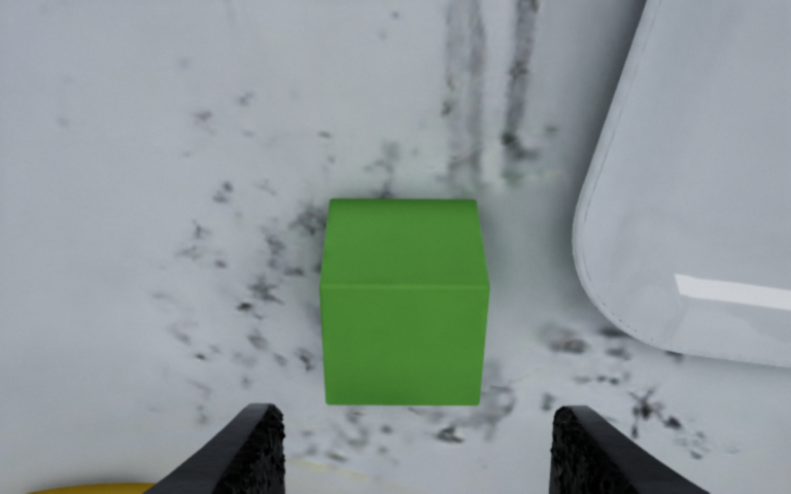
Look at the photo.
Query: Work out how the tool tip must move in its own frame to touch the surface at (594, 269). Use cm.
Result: right: 3.9cm, up: 2.1cm, forward: 4.1cm
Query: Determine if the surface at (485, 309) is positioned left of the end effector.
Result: nope
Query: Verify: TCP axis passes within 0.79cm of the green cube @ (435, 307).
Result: nope
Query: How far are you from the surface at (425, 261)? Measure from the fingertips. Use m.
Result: approximately 0.042m
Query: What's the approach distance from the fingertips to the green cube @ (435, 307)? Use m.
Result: approximately 0.027m
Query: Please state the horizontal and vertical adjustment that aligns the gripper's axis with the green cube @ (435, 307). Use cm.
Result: right: 0.4cm, up: 1.8cm
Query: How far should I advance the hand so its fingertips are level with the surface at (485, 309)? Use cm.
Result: approximately 2.8cm
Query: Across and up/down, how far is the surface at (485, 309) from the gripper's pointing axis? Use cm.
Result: right: 1.4cm, up: 1.7cm
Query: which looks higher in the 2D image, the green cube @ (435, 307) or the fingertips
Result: the green cube @ (435, 307)
